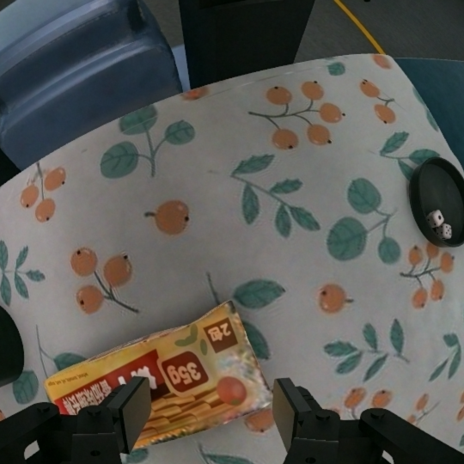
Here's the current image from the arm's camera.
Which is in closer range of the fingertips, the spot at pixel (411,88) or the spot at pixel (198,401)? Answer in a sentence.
Pretty sure it's the spot at pixel (198,401).

